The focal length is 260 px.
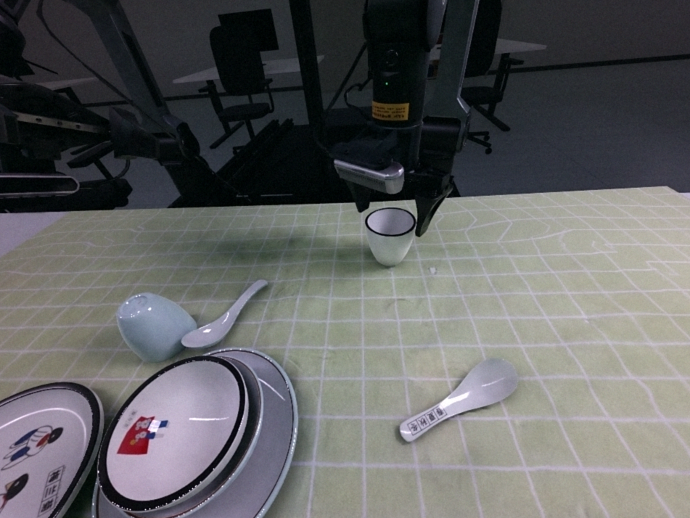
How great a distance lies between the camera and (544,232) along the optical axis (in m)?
0.45

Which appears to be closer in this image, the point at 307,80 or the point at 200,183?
the point at 307,80

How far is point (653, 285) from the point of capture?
0.35m

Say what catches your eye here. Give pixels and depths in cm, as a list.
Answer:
- white cup [395, 240]: 36.6 cm
- plain white spoon [221, 326]: 36.2 cm
- white bowl [170, 459]: 23.1 cm
- light blue cup [144, 321]: 30.2 cm

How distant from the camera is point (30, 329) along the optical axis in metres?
0.39

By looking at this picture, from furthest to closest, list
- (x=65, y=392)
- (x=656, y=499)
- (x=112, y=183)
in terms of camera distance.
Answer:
(x=112, y=183), (x=65, y=392), (x=656, y=499)

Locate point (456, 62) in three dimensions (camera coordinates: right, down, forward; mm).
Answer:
(189, -331, 437)

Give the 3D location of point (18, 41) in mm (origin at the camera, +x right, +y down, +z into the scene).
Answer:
(-402, -268, 326)

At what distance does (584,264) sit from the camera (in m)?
0.39

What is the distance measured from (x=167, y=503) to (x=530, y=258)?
0.51m

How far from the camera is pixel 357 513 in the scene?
21.3cm

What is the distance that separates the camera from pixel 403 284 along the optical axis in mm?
394

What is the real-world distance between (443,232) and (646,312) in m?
0.27

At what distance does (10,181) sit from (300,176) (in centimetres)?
61.4

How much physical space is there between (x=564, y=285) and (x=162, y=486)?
0.50 m

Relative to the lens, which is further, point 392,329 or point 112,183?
point 112,183

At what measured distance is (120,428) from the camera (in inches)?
8.70

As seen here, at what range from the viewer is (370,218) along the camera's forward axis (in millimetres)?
408
